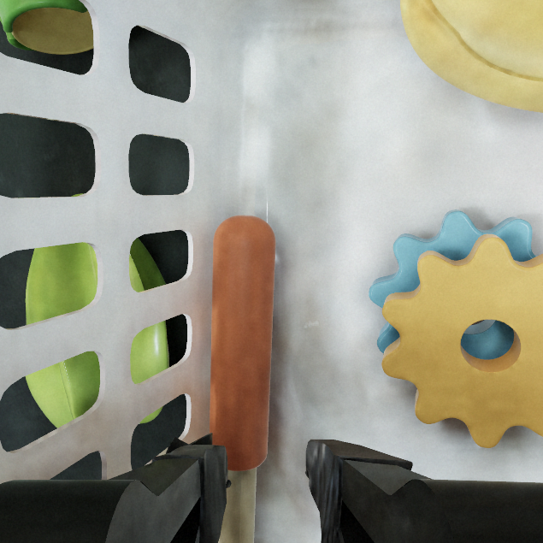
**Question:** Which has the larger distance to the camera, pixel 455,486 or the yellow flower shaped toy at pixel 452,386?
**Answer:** yellow flower shaped toy at pixel 452,386

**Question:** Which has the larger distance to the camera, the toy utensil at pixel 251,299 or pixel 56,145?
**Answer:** pixel 56,145

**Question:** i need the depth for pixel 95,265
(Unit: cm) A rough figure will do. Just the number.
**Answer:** 15

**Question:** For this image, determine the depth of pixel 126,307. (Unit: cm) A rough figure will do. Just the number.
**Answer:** 12

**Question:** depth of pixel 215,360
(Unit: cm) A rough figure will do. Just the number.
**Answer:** 15

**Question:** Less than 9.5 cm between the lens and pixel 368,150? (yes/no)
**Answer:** no

